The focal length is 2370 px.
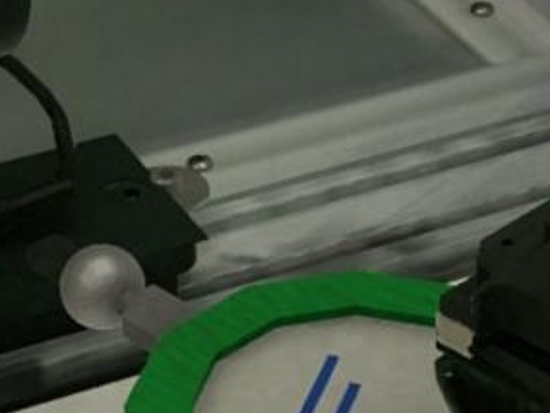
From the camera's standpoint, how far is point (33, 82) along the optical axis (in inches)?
28.81

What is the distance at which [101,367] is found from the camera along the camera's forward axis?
2.396ft

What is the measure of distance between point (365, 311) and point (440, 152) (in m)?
0.244

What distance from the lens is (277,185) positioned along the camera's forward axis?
31.39 inches

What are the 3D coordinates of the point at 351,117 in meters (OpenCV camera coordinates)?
(0.027, -0.031, 0.831)

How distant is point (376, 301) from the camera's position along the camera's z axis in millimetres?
583

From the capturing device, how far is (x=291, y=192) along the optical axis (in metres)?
0.797

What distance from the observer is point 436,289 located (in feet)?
1.927

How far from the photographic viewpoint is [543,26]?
893mm

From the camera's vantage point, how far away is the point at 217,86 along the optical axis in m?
0.848

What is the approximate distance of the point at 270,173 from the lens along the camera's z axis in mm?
801

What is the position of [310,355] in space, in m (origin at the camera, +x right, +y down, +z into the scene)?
(0.009, 0.036, 0.571)

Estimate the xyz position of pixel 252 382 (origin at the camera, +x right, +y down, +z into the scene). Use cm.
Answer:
(-0.5, 4.2, 56.2)
